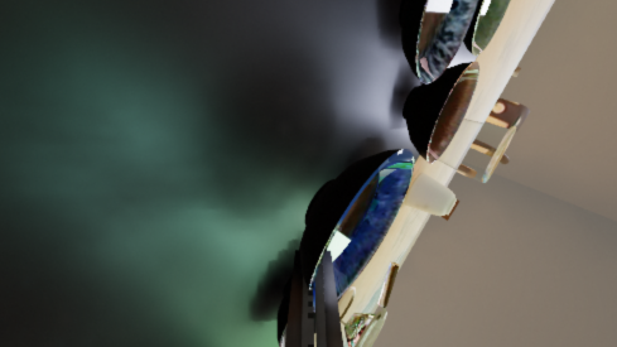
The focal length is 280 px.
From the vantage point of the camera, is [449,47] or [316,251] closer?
[316,251]

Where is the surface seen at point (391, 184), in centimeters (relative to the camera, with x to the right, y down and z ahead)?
(4.6, 0.6, 15.6)

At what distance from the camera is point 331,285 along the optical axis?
0.345ft

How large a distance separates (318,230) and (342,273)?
0.218 ft

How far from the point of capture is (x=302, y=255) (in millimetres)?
111

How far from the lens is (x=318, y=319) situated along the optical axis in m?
0.096

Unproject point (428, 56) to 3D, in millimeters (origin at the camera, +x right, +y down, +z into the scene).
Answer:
(82, -80, 192)

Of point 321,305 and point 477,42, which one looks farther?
point 477,42

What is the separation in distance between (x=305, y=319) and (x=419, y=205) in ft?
1.057

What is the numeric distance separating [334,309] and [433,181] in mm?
326

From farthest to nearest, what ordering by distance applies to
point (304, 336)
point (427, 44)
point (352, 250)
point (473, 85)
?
point (473, 85), point (427, 44), point (352, 250), point (304, 336)

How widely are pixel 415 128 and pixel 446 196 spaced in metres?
0.186

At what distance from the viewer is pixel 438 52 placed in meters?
0.196

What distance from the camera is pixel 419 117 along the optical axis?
212mm

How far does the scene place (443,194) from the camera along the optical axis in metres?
0.365

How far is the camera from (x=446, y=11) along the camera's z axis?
186 millimetres

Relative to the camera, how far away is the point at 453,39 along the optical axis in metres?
0.196
